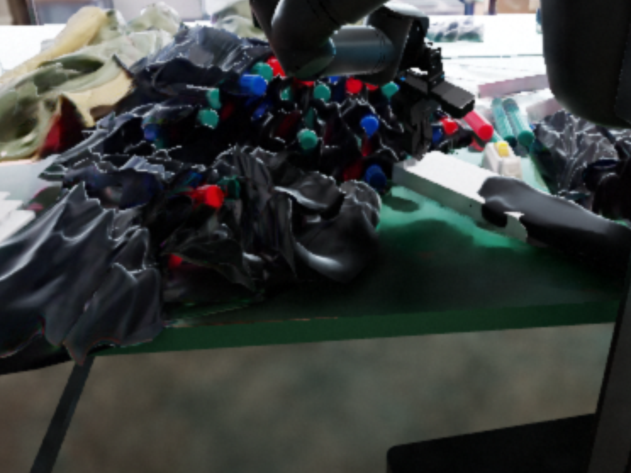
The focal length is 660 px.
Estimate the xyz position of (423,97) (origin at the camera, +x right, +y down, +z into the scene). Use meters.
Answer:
(0.193, -0.249, 1.170)

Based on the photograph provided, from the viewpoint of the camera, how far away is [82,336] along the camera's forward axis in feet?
2.768

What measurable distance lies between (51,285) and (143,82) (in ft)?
2.109

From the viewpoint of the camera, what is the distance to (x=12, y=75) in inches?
61.66

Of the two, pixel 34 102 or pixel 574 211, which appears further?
pixel 34 102

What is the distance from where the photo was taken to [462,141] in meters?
1.511

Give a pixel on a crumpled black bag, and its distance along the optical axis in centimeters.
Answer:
(311, 200), 106.9 centimeters

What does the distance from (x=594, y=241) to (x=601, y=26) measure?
40.0 centimetres

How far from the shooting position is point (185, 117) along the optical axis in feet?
4.130

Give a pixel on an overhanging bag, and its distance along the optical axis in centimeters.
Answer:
[126,302], 89.4 centimeters

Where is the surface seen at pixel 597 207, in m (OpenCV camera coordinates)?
(0.519, -0.053, 1.182)

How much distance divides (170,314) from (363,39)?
1.633ft

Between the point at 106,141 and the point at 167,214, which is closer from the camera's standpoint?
the point at 167,214

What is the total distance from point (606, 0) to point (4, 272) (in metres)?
0.874

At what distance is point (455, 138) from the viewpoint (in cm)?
148.3

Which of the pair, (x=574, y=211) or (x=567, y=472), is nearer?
(x=574, y=211)

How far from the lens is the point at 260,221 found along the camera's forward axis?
1110 millimetres

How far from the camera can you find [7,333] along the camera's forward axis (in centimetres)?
84.7

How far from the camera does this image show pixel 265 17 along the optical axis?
854 mm
